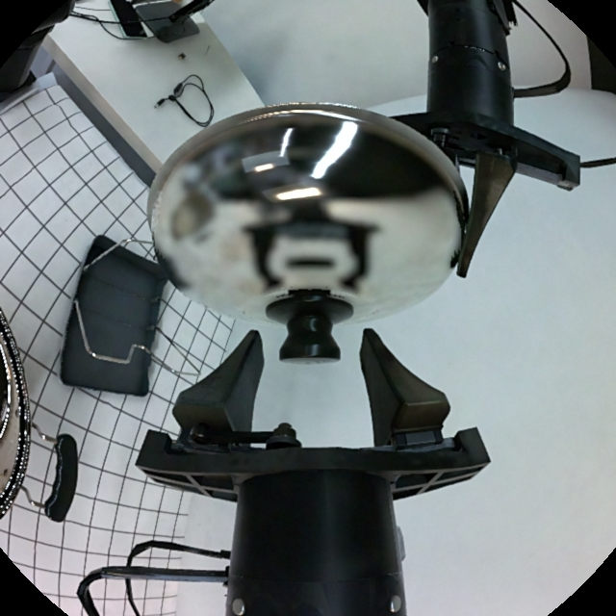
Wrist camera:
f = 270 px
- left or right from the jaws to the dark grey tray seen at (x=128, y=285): left
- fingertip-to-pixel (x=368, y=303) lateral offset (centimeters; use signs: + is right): 3.3
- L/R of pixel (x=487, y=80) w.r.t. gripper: right
